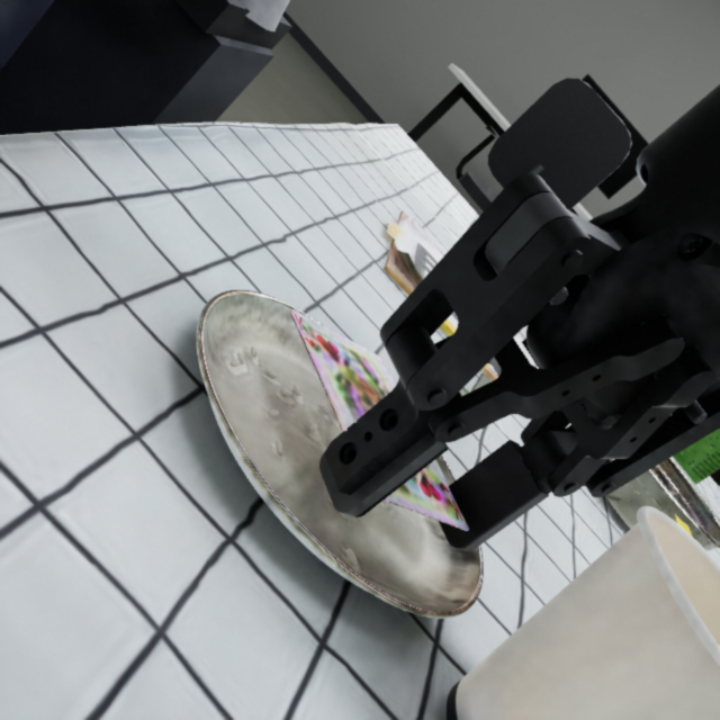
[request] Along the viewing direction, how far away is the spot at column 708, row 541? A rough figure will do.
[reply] 56 centimetres
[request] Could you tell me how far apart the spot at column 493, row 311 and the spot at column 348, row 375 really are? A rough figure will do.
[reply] 11 centimetres
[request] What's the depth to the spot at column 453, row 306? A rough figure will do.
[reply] 20 centimetres
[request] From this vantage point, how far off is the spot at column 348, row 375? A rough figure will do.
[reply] 29 centimetres
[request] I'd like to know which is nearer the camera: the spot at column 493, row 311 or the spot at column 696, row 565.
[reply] the spot at column 493, row 311
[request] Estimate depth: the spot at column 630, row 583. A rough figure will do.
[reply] 21 centimetres
